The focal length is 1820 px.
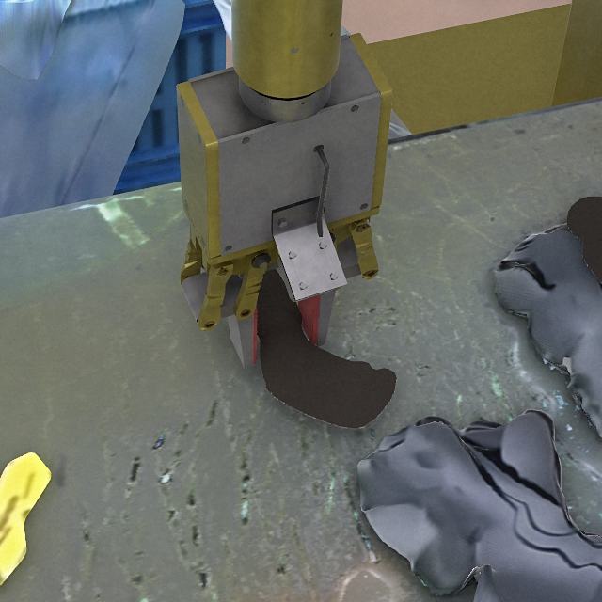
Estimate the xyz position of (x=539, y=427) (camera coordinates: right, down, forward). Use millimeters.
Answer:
(131, 70, 1001)

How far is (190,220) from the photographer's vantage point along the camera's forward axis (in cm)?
89.7

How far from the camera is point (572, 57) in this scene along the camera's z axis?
1.678 m

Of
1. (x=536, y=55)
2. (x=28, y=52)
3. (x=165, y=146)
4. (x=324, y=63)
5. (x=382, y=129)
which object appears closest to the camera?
(x=324, y=63)

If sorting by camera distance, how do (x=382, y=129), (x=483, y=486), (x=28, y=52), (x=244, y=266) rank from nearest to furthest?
(x=382, y=129) < (x=244, y=266) < (x=483, y=486) < (x=28, y=52)

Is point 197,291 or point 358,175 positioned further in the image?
point 197,291

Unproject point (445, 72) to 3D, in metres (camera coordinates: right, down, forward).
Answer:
(0.149, -0.236, 1.879)

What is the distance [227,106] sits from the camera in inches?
32.41

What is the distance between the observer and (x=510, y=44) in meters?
1.906

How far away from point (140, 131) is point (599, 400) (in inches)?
30.84

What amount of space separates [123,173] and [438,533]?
2.773 feet

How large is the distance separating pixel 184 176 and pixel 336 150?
0.078 metres

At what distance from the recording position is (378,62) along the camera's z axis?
6.186 ft

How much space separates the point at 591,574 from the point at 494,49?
104.7 cm

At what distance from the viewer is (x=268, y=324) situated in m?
1.003

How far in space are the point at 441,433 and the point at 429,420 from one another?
0.057 ft

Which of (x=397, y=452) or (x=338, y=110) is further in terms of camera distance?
(x=397, y=452)

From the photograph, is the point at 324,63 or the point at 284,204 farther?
the point at 284,204

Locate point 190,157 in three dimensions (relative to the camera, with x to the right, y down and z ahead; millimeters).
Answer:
(-52, -67, 850)

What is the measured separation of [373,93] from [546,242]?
0.922 ft

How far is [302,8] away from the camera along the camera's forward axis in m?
0.754

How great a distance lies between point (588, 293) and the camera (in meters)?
1.050

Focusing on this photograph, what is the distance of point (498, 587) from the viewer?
926mm
